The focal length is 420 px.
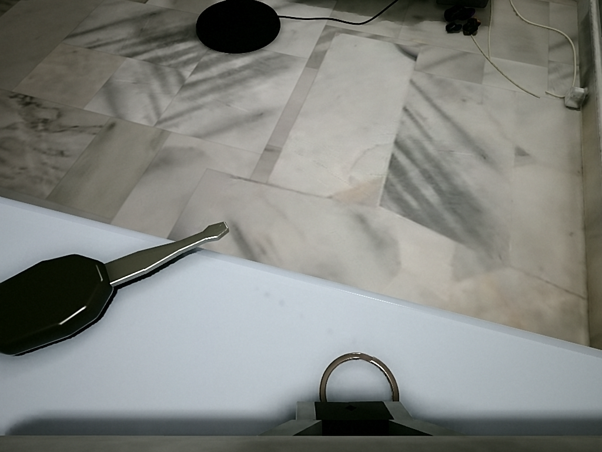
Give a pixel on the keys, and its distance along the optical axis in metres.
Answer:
(334, 362), 0.135 metres

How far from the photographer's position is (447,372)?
0.136 metres

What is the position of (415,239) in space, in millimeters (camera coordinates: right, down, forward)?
(282, 34, 1021)

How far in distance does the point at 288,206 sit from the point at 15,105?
0.920 metres

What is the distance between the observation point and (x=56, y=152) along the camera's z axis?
1.170 meters

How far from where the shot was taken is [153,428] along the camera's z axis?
12.8 centimetres

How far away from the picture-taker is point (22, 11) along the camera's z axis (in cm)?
153.3

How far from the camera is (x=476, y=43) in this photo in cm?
142.6

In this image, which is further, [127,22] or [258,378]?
[127,22]

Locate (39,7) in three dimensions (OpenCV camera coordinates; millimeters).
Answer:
(-970, -808, 1544)

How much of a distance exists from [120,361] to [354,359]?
0.077 m

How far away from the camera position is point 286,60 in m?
1.383

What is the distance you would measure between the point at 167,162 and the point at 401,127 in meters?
0.679

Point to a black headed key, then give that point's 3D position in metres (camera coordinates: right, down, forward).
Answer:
(42,298), at (-0.087, 0.024, 0.139)

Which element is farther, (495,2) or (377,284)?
(495,2)

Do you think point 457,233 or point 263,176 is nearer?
point 457,233

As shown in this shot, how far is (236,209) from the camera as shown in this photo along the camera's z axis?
106.9 cm

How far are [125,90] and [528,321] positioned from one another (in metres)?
1.287

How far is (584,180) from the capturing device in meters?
1.110
